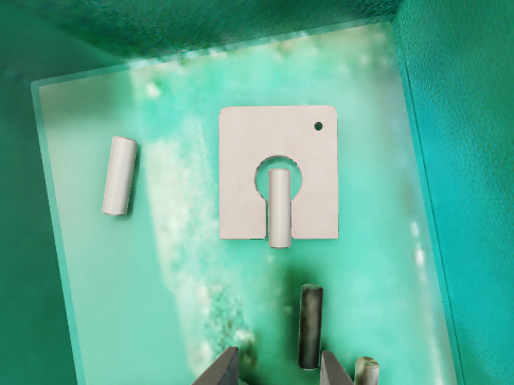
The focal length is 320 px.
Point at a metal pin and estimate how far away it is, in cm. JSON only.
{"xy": [312, 292], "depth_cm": 12.8}
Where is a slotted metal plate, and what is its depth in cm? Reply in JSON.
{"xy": [265, 136], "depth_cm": 13.3}
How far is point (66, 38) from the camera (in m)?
0.118
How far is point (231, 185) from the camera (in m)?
0.133
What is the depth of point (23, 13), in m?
0.103
